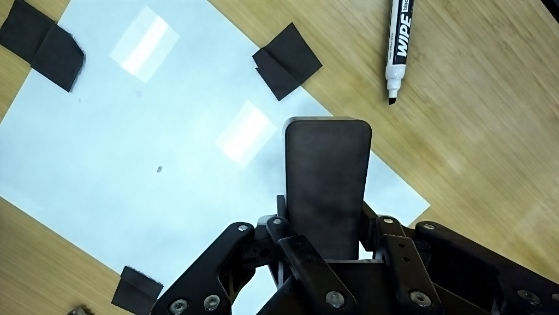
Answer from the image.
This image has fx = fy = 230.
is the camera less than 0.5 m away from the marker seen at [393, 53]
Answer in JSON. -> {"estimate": true}
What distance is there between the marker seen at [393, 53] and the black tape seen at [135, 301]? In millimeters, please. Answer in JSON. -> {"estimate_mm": 397}
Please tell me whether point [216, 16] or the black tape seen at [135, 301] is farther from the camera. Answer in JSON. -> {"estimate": "black tape seen at [135, 301]"}
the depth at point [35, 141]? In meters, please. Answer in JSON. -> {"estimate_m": 0.232}
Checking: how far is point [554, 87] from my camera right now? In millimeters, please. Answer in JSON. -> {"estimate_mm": 221}
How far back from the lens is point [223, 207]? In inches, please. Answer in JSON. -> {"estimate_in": 9.7}
